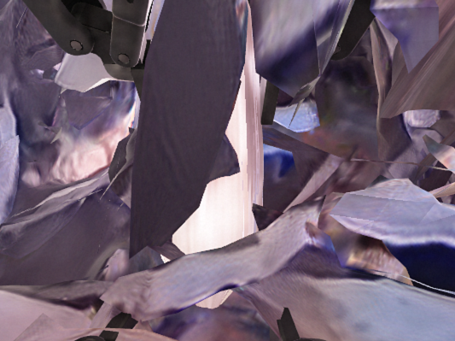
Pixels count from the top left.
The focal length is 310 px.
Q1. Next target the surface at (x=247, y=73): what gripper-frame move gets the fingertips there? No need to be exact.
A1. 2 centimetres to the right; 12 centimetres up; 1 centimetre forward

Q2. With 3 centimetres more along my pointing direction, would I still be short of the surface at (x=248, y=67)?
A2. no

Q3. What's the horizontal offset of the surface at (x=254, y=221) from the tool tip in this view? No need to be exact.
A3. 2 centimetres to the right

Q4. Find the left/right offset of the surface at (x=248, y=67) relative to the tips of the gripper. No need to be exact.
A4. 2 centimetres to the right

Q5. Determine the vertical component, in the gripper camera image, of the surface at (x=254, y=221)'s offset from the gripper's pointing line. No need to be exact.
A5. 4 centimetres up

